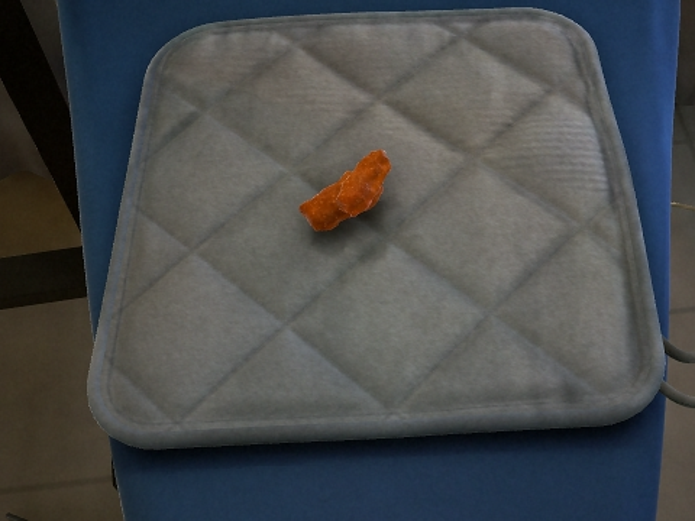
<question>Looking at this photo, what's the depth of the spot at (634, 162)? [mm] Answer in a sentence.</question>
<answer>The camera is separated from the spot at (634, 162) by 397 millimeters.</answer>
<question>Distance of the spot at (576, 64) relative to the spot at (23, 48)? [mm] Answer in a sentence.</question>
<answer>As the crow flies, the spot at (23, 48) to the spot at (576, 64) is 650 millimeters.</answer>
<question>What's the camera depth reading for the spot at (549, 459)? [mm] Answer in a sentence.</question>
<answer>The distance between the lens and the spot at (549, 459) is 328 millimeters.</answer>
